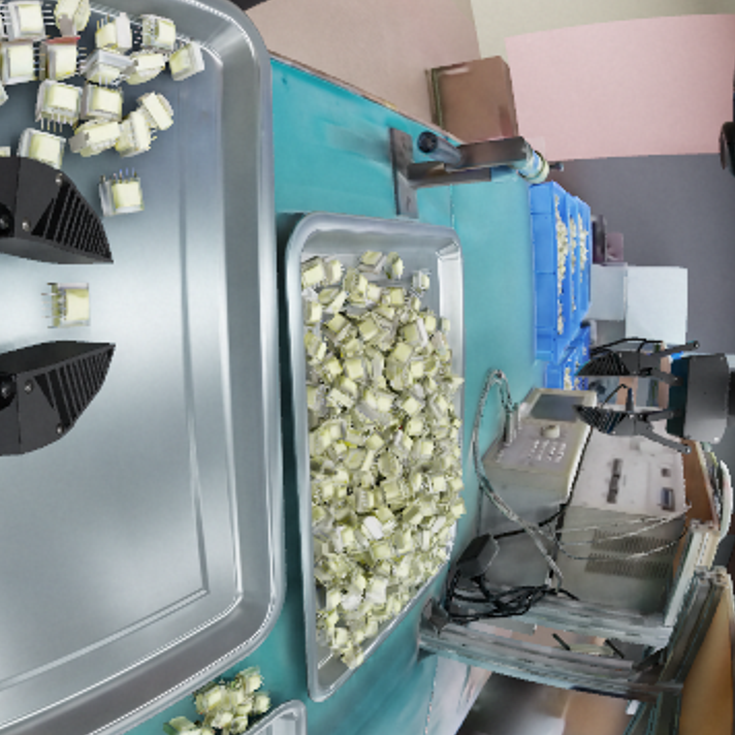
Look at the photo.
[INFO] the point at 180,27 depth: 20 centimeters
[INFO] camera range to the blue divided bin at 548,335: 97 centimeters
[INFO] the transformer at 71,308 range from camera: 16 centimeters
[INFO] the point at 566,312 camera range: 114 centimeters
